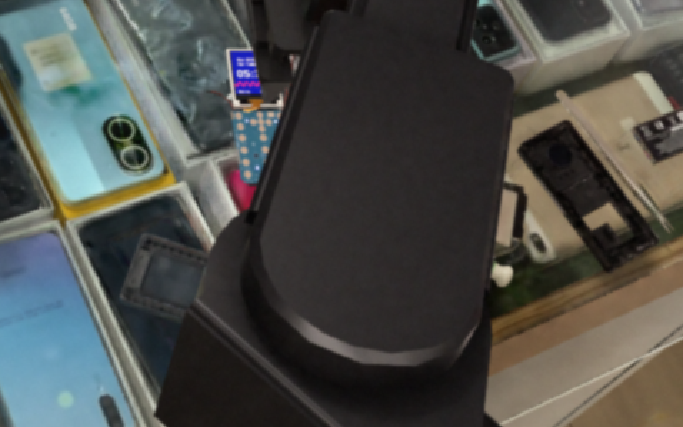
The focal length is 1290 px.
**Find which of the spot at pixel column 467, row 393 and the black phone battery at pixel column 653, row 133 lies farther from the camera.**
The black phone battery at pixel column 653, row 133 is the more distant one.

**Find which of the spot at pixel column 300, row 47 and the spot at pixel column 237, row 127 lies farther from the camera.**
The spot at pixel column 237, row 127 is the more distant one.

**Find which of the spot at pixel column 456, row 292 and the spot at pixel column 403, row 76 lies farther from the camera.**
The spot at pixel column 403, row 76 is the more distant one.

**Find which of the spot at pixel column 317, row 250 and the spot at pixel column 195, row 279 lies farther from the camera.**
The spot at pixel column 195, row 279 is the more distant one.

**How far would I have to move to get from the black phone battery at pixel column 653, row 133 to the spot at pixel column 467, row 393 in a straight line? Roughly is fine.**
Approximately 59 centimetres.

